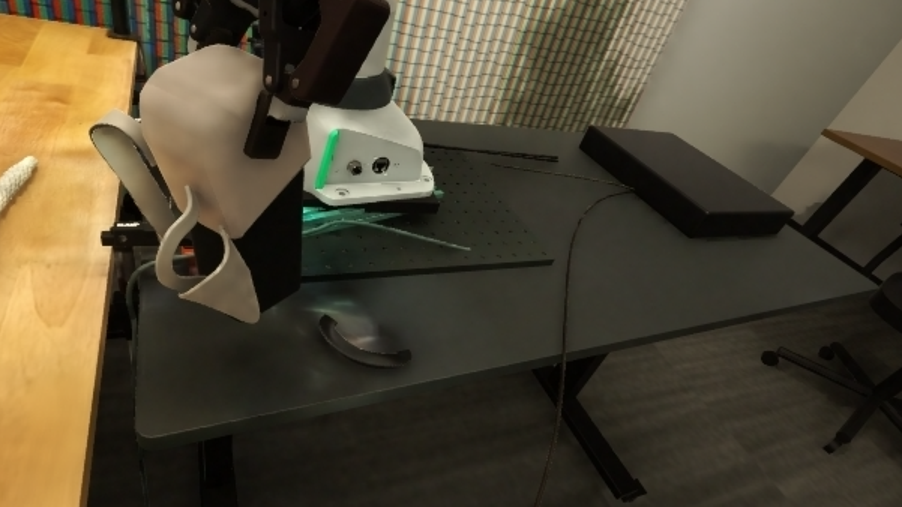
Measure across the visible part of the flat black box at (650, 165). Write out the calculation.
Physical size ≈ 38.3 cm
Edge pixels: (588, 126), (759, 235)
Size in pixels = √((759 − 588)² + (235 − 126)²) = 203 px
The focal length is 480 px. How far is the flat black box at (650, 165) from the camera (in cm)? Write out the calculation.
Depth = focal length × physical size / size in pixels = 480 × 38.3 / 203 = 90.6 cm
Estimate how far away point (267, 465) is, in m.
1.09
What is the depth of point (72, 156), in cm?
60.0
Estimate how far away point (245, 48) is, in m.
1.29
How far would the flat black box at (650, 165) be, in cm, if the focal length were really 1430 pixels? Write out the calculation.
Depth = focal length × physical size / size in pixels = 1430 × 38.3 / 203 = 269.8 cm
